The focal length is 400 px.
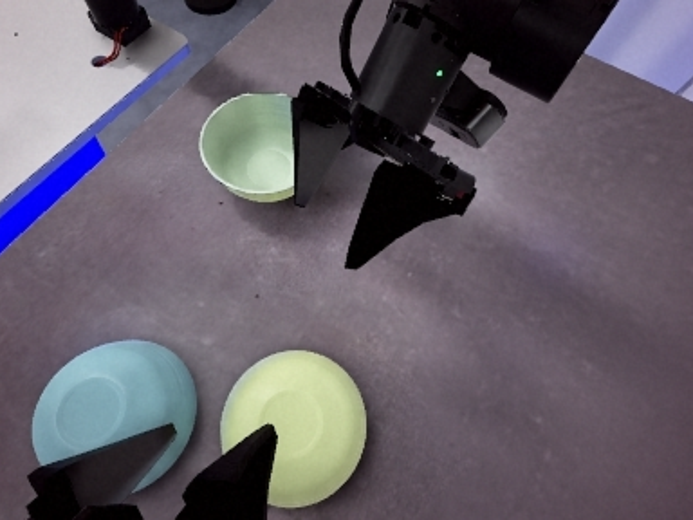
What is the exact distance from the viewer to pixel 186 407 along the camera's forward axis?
36.0 centimetres

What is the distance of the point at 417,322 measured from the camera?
1.391 ft

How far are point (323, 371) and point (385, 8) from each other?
0.545 metres

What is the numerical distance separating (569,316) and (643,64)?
1.157 m

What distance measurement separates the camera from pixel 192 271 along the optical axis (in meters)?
0.428

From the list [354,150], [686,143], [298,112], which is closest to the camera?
[298,112]

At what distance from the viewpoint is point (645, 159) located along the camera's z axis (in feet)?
1.734

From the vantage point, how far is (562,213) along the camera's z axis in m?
0.488

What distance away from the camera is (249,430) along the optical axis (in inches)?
12.73

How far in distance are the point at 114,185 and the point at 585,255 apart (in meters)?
0.549

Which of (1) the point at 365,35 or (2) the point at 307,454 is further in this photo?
(1) the point at 365,35

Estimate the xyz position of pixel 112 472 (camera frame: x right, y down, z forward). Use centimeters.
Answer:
(-15.1, 13.7, 25.7)

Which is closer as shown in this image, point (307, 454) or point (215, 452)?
point (307, 454)

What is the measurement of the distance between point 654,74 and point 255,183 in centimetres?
131.5

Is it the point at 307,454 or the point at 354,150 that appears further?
the point at 354,150

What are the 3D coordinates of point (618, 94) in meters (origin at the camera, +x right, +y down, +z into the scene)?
(0.378, -0.230, 0.570)

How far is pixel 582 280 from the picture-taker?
0.456 metres

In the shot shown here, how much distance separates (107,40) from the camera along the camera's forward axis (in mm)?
553

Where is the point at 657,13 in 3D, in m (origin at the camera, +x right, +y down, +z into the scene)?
(0.826, -0.655, 1.089)

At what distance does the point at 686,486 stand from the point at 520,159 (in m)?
0.375

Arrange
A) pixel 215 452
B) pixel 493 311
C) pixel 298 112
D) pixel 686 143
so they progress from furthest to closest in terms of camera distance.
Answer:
pixel 686 143 → pixel 493 311 → pixel 215 452 → pixel 298 112

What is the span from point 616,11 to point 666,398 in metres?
1.161

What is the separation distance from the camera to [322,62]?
55.7cm
